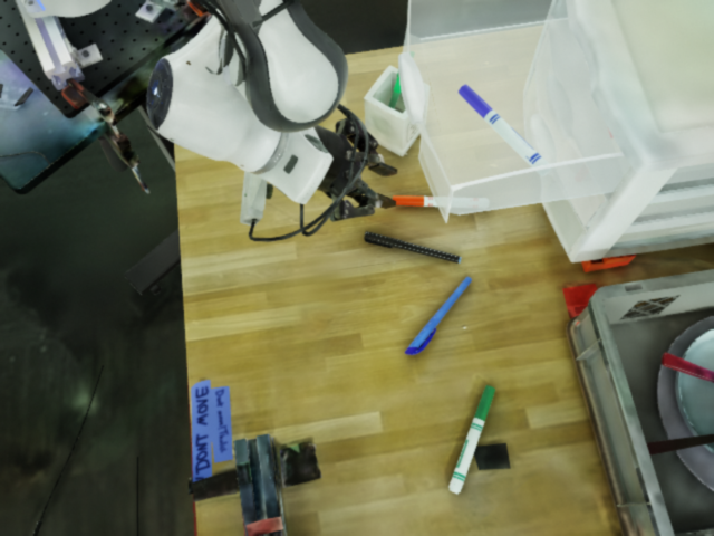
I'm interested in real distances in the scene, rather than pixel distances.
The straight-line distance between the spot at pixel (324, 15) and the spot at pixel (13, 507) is 63 inches.
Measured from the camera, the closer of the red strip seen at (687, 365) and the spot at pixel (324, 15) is the red strip seen at (687, 365).
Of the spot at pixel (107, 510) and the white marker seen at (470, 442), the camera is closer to the white marker seen at (470, 442).
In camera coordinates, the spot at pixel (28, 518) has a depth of 60 inches.
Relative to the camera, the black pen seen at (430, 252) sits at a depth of 35 inches.
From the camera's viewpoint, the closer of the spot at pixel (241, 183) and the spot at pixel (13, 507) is the spot at pixel (241, 183).
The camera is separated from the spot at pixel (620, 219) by 28 inches.
